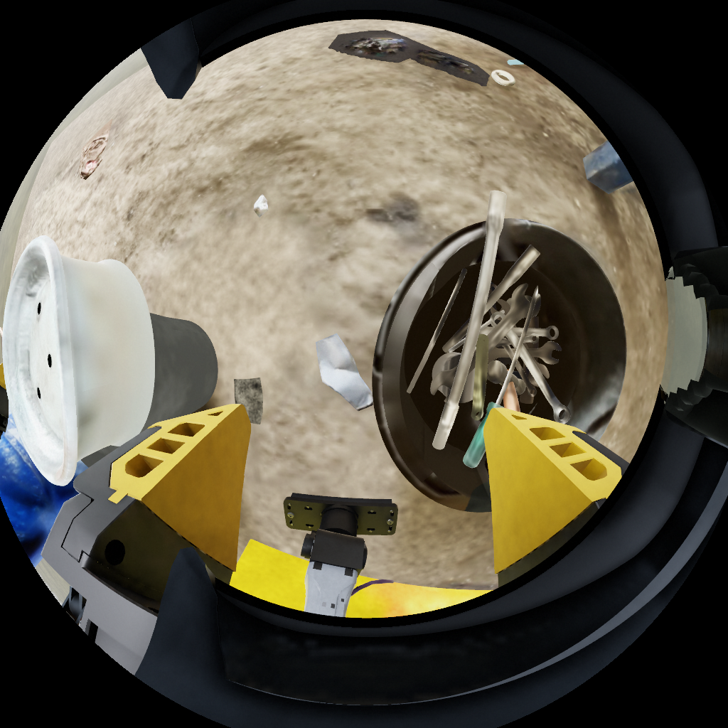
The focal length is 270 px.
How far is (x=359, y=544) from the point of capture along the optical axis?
0.981 ft

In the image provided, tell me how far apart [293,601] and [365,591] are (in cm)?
15.8

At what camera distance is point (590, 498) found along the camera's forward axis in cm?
3.8

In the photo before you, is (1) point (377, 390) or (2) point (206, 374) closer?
(1) point (377, 390)

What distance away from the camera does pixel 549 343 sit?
0.323 m

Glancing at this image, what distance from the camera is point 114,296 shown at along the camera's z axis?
0.452ft

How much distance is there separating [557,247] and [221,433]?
349 mm

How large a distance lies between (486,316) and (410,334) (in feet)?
0.409

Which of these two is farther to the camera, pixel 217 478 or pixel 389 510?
pixel 389 510

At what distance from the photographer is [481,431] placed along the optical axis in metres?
0.309

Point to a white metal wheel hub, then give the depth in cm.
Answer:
(66, 350), 8.3 cm

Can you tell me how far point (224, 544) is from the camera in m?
0.067

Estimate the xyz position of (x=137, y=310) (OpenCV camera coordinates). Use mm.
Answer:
(-185, -44, 160)

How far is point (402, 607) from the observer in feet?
1.277

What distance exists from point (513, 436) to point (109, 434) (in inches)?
10.47

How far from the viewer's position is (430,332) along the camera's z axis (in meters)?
0.366

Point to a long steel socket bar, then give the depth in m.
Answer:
[496,220], 0.207 m

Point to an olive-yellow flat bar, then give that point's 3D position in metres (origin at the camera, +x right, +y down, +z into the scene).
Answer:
(478, 391), at (0.145, 0.035, 0.317)

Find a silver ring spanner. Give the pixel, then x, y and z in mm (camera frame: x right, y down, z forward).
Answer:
(542, 384), at (247, 28, 312)

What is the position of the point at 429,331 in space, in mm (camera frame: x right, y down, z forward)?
(93, -45, 366)
